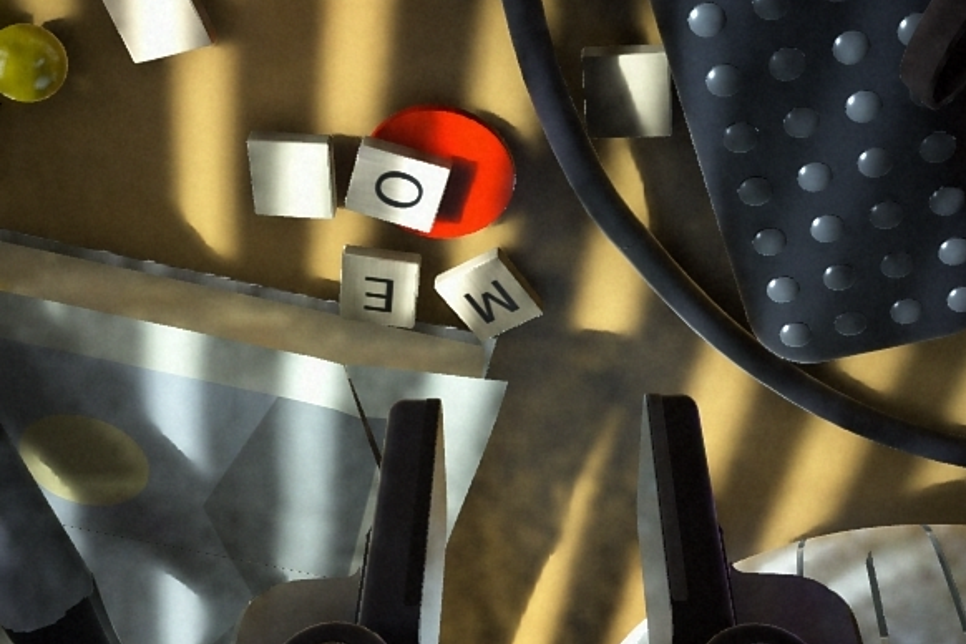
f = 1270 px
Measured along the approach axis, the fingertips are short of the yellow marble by 113 millimetres.
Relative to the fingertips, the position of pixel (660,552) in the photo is lower.
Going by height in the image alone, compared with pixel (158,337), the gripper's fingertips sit lower.
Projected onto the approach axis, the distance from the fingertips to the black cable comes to 108 millimetres.
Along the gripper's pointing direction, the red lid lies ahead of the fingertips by 121 millimetres.
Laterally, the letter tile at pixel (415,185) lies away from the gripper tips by 26 millimetres left.
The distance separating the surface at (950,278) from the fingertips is 140 millimetres.
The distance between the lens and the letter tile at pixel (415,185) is 276 millimetres.
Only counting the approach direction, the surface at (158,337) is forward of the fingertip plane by 110 millimetres.
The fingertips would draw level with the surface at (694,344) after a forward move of 127 millimetres.
